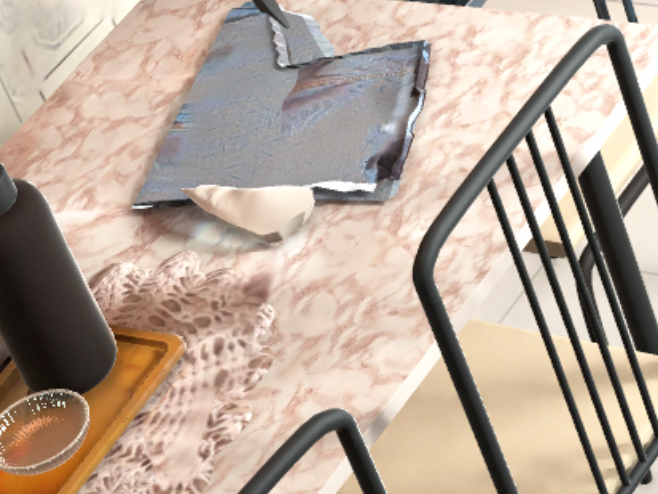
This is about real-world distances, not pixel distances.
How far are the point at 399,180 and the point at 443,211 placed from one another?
1.311 feet

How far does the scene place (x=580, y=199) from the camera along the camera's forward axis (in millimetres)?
2943

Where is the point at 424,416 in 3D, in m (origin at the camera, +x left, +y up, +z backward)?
(-0.118, -0.209, -3.332)

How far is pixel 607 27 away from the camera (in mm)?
2929

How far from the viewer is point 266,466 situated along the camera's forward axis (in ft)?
8.327

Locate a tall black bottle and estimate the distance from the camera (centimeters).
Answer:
[72, 340], 297.0 centimeters

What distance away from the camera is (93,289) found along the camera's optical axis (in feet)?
10.422

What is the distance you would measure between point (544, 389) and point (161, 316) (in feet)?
1.659

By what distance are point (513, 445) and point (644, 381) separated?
0.211 m

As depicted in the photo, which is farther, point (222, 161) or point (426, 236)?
point (222, 161)

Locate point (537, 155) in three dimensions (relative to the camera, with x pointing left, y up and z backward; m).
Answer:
(-0.220, 0.096, -2.864)

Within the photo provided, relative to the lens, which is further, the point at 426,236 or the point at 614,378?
the point at 614,378

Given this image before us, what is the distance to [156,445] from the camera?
2.922 meters

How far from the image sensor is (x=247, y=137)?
3307mm

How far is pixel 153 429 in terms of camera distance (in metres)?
2.944

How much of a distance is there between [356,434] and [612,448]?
55.4cm

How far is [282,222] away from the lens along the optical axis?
311.7 cm
